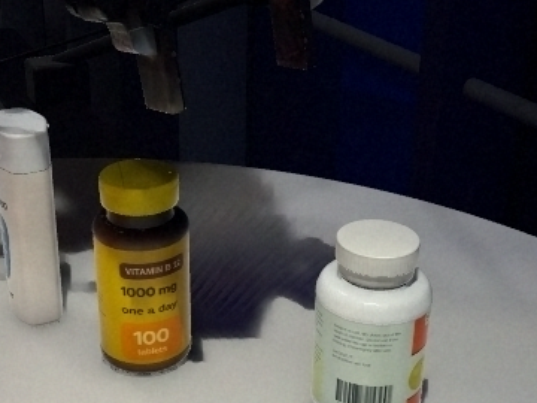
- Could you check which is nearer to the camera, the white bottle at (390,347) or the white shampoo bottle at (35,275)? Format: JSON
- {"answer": "white bottle"}
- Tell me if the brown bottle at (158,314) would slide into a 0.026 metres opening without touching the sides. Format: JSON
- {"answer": false}
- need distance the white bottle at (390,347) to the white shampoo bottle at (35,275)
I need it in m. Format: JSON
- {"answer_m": 0.210}
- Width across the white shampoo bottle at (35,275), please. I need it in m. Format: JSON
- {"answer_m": 0.032}
